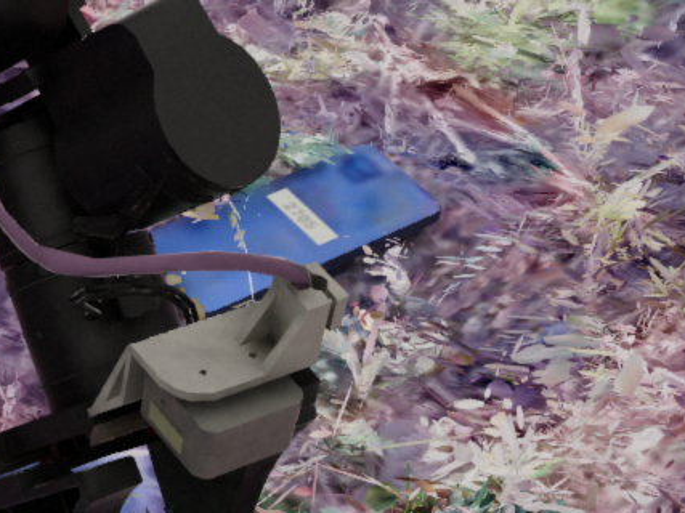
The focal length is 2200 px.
Input: Distance of point (87,512) from the lens?
Output: about 76.9 cm
Input: Which of these two is further from the camera: point (127,281), point (629,284)?
Output: point (629,284)
Input: Which is farther from the spot the photo was taken from, point (233,189) or point (345,481)?
Output: point (345,481)
Input: How far back from the lens is point (567,329)?
Output: about 120.2 cm
Input: Given 100 cm, is point (361,169) nearer the camera than that? Answer yes or no.
Output: no
